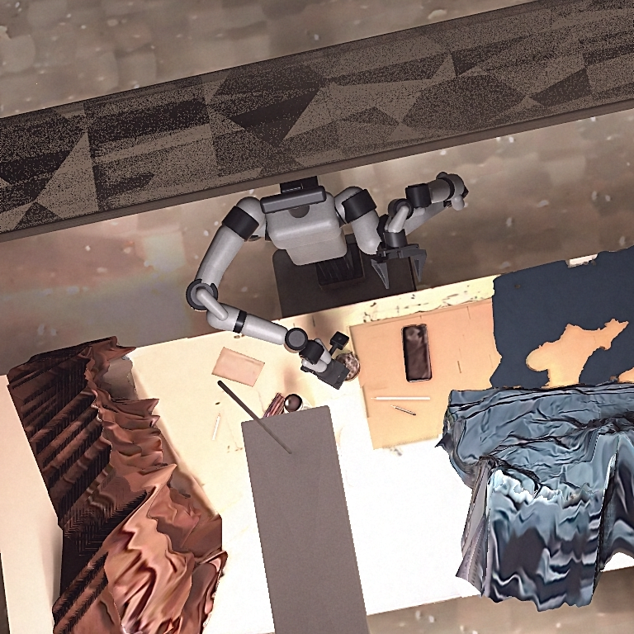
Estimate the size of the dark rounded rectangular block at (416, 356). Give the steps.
Actual size: about 16.8 cm
Edges: (413, 326), (419, 381)
Size in the image = sqrt((419 - 413)^2 + (381 - 326)^2) = 55 px
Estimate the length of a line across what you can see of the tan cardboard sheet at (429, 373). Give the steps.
Actual size: about 42.2 cm
Edges: (360, 387), (500, 360)
Size in the image = sqrt((500 - 360)^2 + (387 - 360)^2) = 143 px
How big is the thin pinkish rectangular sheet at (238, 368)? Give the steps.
Actual size: about 13.6 cm
Edges: (217, 360), (258, 376)
Size in the image = sqrt((258 - 217)^2 + (376 - 360)^2) = 44 px
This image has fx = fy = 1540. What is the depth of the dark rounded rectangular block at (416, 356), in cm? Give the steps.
Depth = focal length * actual size / size in the image = 1540 * 16.8 / 55 = 470.4 cm
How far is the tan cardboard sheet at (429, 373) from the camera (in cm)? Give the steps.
Depth = focal length * actual size / size in the image = 1540 * 42.2 / 143 = 454.5 cm
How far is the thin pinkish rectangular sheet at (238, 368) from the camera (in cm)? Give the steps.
Depth = focal length * actual size / size in the image = 1540 * 13.6 / 44 = 476.0 cm
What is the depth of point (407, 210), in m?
4.036
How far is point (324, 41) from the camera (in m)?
5.843
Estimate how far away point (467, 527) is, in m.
4.419
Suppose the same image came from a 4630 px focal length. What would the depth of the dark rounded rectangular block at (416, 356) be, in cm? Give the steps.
Depth = focal length * actual size / size in the image = 4630 * 16.8 / 55 = 1414.3 cm
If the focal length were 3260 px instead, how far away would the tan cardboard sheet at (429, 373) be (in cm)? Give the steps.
Depth = focal length * actual size / size in the image = 3260 * 42.2 / 143 = 962.0 cm
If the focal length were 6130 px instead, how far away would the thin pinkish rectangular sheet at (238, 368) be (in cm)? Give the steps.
Depth = focal length * actual size / size in the image = 6130 * 13.6 / 44 = 1894.7 cm
